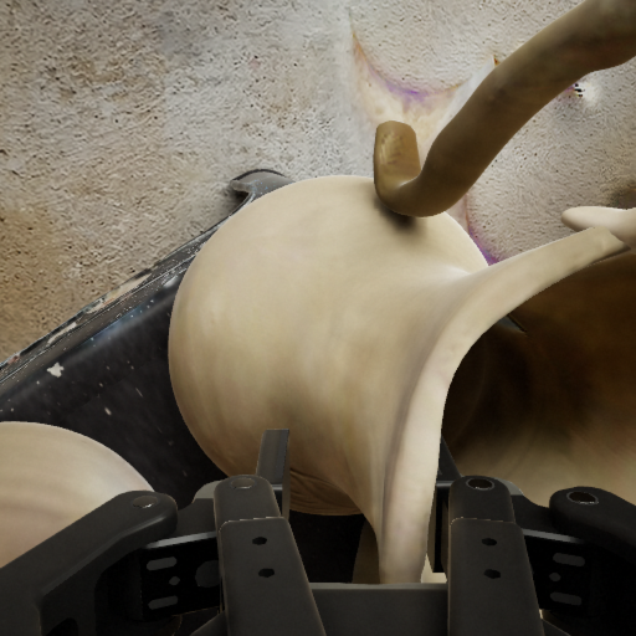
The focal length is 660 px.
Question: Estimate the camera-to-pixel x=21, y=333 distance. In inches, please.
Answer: 23.8 inches

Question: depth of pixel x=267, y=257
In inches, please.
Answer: 10.5 inches

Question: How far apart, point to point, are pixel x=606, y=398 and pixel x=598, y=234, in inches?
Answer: 3.5 inches

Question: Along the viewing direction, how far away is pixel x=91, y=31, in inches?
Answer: 22.8 inches

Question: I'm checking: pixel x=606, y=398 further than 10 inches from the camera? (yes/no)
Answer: no

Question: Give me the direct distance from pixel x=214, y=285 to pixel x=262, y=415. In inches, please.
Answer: 2.3 inches

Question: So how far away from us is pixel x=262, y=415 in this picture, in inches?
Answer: 10.1 inches

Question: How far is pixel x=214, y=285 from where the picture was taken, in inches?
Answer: 10.8 inches

